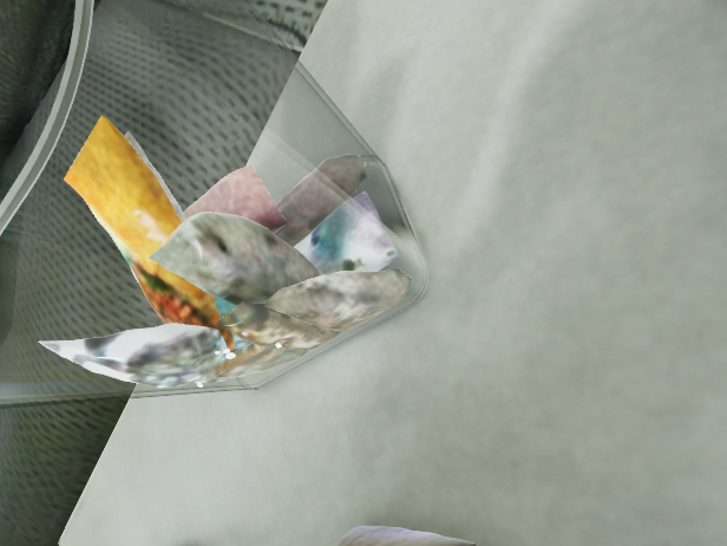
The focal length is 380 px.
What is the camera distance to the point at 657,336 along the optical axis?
13.0 centimetres

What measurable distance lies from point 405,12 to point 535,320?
0.188 meters

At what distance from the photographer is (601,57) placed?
6.78 inches

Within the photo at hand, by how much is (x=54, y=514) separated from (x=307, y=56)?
564 mm

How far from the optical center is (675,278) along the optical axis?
0.133 meters

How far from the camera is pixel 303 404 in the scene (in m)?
0.209

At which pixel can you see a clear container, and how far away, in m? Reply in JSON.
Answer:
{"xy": [64, 64], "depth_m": 0.153}

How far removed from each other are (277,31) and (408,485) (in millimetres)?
443

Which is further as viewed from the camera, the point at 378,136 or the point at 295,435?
the point at 378,136

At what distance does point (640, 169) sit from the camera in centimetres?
15.1

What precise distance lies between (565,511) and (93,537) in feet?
1.241

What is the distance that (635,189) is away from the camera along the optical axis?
0.150m

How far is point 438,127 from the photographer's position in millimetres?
208

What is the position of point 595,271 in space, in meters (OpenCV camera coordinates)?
(0.094, 0.003, 0.148)

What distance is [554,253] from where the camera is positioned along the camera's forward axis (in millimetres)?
159

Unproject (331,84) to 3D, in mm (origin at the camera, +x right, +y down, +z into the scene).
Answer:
(-17, -108, 261)
